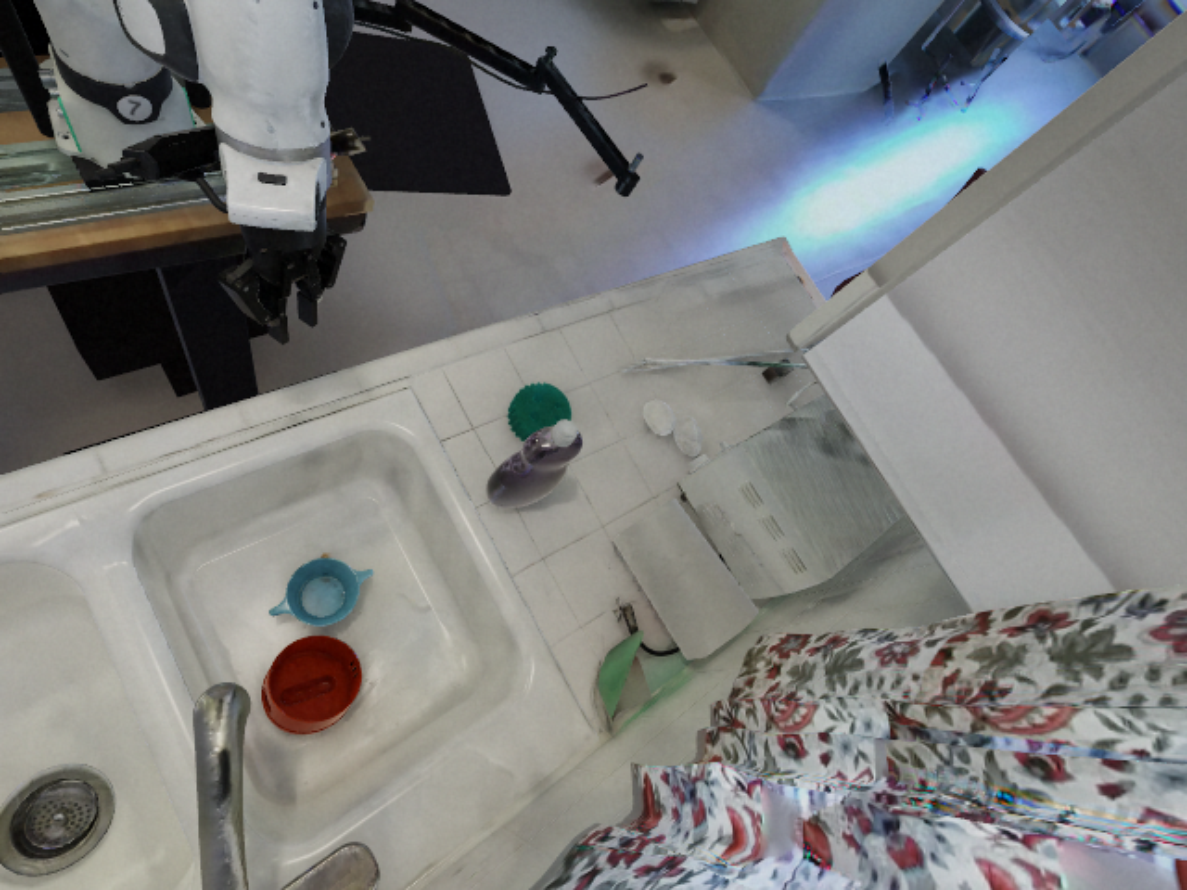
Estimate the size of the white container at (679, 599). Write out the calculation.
Physical size ~ 20.0 cm
Edge pixels: (642, 517), (726, 641)
Apparent size = sqrt((726 - 642)**2 + (641 - 517)**2) = 150 px
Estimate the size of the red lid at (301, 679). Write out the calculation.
Physical size ~ 12.6 cm
Edge pixels: (274, 661), (347, 709)
Apparent size = sqrt((347 - 274)**2 + (709 - 661)**2) = 87 px
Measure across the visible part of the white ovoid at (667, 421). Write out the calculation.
Physical size ~ 11.8 cm
Edge pixels: (645, 406), (700, 444)
Apparent size = sqrt((700 - 645)**2 + (444 - 406)**2) = 67 px
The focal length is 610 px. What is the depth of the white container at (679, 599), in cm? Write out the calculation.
Distance from the camera = focal length * physical size / apparent size = 610 * 20.0 / 150 = 81.3 cm
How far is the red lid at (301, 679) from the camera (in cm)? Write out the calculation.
Distance from the camera = focal length * physical size / apparent size = 610 * 12.6 / 87 = 88.3 cm
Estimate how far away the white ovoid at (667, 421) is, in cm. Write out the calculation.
Distance from the camera = focal length * physical size / apparent size = 610 * 11.8 / 67 = 107.4 cm
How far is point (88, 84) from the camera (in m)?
0.74
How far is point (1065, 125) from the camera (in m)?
0.35
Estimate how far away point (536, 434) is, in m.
0.72
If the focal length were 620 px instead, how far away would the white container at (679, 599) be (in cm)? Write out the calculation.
Distance from the camera = focal length * physical size / apparent size = 620 * 20.0 / 150 = 82.7 cm
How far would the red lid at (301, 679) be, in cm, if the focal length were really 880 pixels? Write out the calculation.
Distance from the camera = focal length * physical size / apparent size = 880 * 12.6 / 87 = 127.4 cm
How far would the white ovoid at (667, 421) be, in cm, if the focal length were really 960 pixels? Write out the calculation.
Distance from the camera = focal length * physical size / apparent size = 960 * 11.8 / 67 = 169.1 cm
